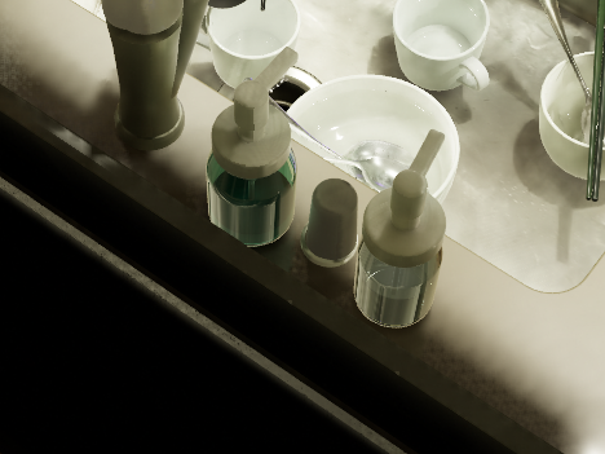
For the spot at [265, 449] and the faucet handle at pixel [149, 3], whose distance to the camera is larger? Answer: spot at [265, 449]
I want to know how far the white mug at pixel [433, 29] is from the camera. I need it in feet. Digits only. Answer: 5.2
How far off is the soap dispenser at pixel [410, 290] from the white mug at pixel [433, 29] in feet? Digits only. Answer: 1.5
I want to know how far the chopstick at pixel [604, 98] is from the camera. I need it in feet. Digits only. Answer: 4.9
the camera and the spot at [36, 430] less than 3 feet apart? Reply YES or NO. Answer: NO
